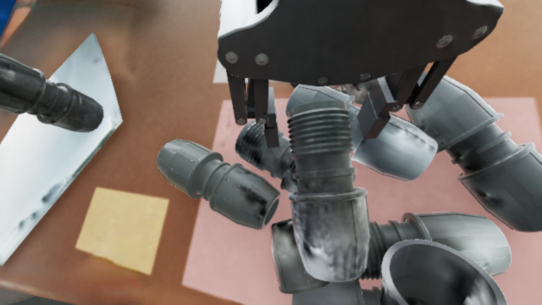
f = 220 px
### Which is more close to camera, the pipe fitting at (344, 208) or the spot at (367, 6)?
the spot at (367, 6)

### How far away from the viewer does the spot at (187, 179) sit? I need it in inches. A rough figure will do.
approximately 7 in

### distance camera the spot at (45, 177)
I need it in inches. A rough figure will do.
approximately 10 in

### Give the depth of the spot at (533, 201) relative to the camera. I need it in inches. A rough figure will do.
approximately 5 in

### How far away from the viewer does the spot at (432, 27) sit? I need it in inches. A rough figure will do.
approximately 3 in

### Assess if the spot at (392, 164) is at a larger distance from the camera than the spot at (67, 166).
no

